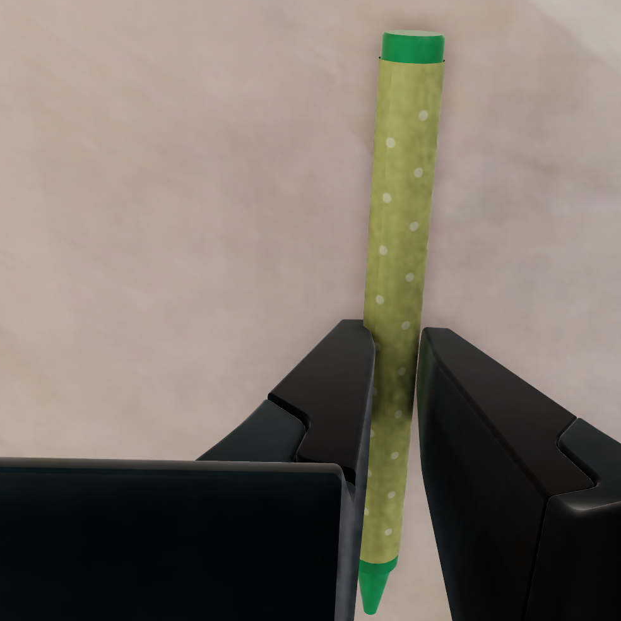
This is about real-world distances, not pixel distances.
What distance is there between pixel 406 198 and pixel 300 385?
0.029 metres

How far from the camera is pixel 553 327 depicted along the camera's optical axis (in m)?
0.144

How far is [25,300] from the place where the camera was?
14.3cm

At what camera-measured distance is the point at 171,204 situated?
0.135 metres

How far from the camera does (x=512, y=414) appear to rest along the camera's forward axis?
82 millimetres

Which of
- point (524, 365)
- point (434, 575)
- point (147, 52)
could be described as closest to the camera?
point (147, 52)

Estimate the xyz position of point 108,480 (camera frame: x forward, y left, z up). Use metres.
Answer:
(0.040, 0.010, -0.009)

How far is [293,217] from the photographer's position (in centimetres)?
13.5

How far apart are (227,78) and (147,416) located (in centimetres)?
6.6

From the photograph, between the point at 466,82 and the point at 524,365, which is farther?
the point at 524,365

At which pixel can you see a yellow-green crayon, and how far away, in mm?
[411, 176], 96 mm

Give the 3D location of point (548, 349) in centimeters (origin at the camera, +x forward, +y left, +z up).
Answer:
(14.6, -4.4, -0.7)

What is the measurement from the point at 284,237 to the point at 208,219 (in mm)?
14

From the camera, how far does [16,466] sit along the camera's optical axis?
0.040m

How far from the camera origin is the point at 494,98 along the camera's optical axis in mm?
126

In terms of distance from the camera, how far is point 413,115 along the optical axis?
0.305 ft

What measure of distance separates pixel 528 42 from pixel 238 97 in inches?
1.84

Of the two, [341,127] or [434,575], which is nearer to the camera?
[341,127]
